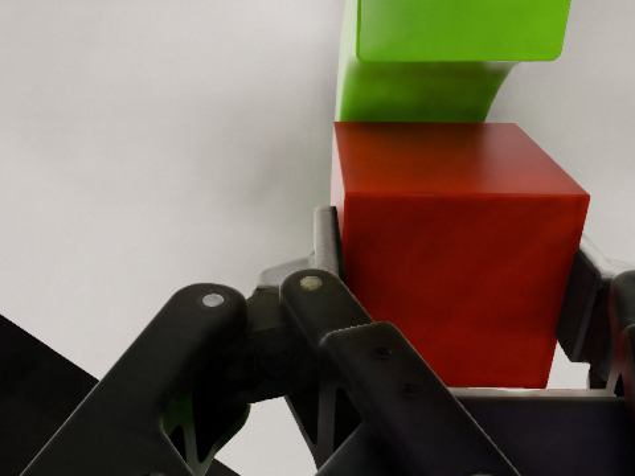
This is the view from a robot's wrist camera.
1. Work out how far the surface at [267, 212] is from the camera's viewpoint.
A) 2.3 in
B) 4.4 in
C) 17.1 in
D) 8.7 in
D
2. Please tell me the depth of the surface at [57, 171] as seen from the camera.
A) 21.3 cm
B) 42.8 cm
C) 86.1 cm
A
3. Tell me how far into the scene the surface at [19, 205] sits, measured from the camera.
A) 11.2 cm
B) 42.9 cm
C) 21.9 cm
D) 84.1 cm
C
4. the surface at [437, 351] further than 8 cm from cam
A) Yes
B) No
A
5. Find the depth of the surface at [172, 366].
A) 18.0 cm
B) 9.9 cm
B
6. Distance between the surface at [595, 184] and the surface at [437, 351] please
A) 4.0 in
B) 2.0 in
A
